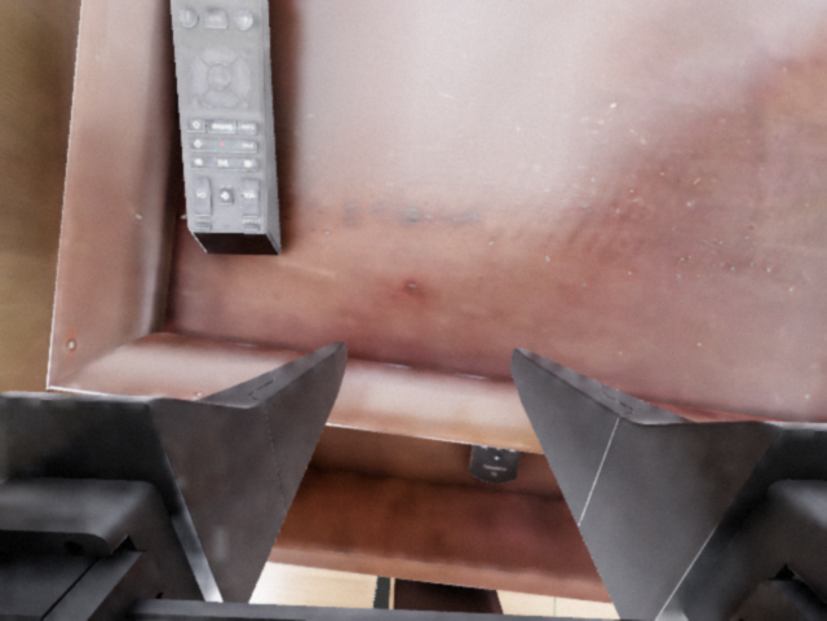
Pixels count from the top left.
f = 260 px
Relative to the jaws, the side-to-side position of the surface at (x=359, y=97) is 4.1 centimetres to the left.
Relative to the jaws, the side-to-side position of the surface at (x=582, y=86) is 9.5 centimetres to the right.
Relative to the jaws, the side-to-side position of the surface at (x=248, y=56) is 9.3 centimetres to the left.
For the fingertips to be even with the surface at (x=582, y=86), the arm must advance 10.0 centimetres.
